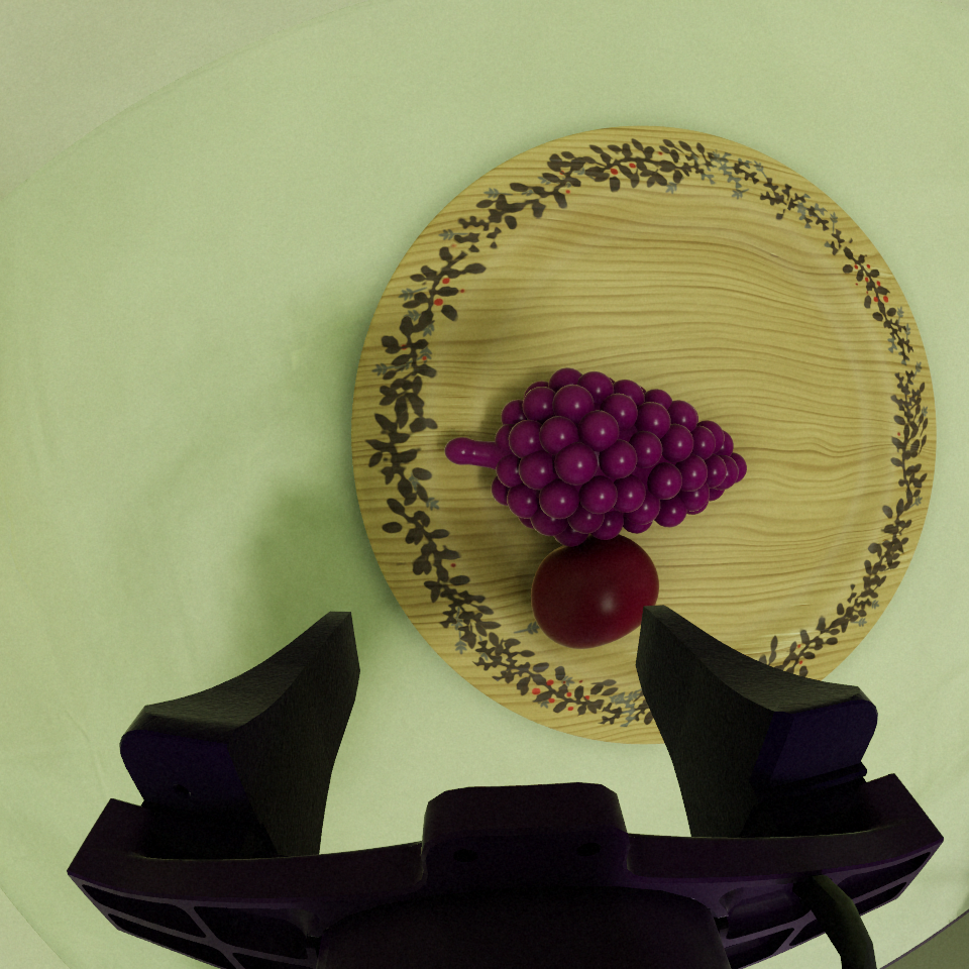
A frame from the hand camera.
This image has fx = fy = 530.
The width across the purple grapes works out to 7.8 cm.
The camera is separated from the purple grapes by 18.2 cm.
